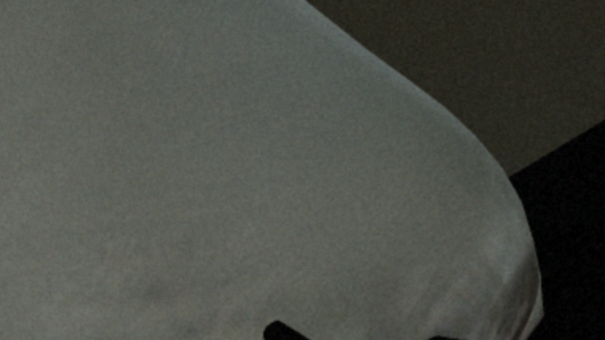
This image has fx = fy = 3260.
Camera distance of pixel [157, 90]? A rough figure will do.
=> That's 0.81 m.
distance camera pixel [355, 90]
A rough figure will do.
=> 0.80 m, roughly.
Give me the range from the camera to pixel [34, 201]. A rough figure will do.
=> Roughly 0.80 m from the viewpoint.
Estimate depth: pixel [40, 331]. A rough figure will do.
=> About 0.79 m from the camera.
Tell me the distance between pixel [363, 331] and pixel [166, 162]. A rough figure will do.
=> It comes to 0.07 m.
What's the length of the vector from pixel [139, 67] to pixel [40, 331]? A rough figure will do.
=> About 0.07 m, straight-line.
